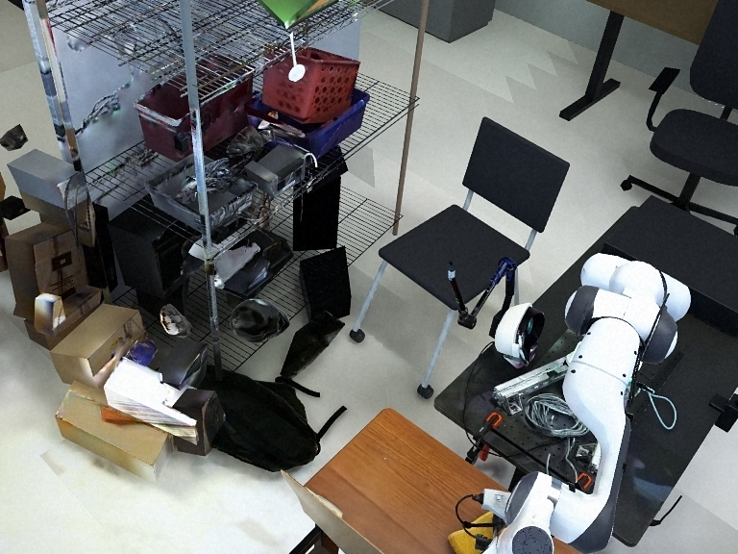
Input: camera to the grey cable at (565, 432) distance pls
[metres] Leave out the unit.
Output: 1.95
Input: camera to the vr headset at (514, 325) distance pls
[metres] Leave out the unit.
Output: 2.04
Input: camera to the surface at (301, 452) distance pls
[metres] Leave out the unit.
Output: 2.58
